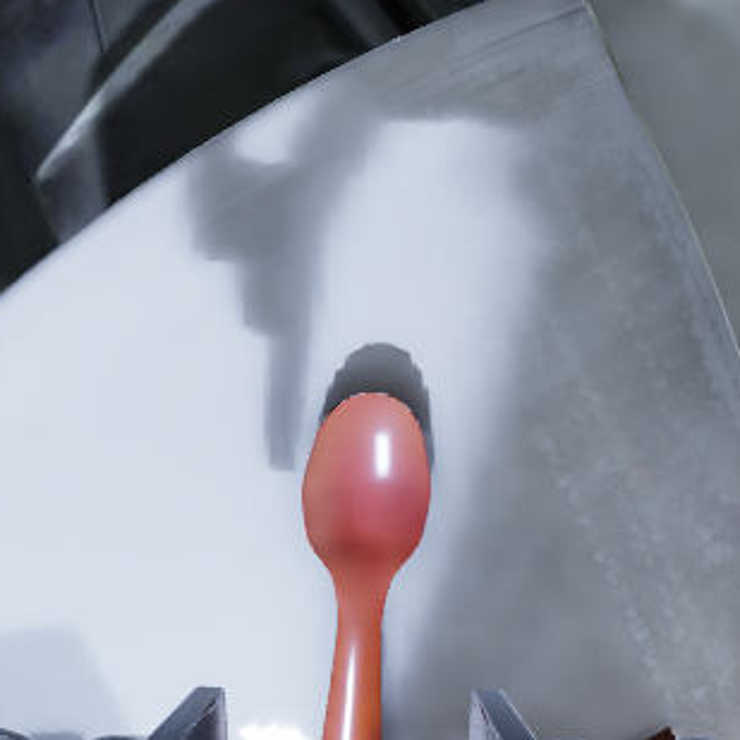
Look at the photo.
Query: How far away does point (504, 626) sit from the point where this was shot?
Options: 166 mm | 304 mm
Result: 166 mm
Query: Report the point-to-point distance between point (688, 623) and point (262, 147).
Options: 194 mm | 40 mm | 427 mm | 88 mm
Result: 194 mm
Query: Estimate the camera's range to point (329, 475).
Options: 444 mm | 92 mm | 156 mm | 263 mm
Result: 156 mm
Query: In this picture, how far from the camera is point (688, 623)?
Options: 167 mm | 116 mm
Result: 167 mm
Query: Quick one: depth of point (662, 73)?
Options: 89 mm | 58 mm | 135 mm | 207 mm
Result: 135 mm
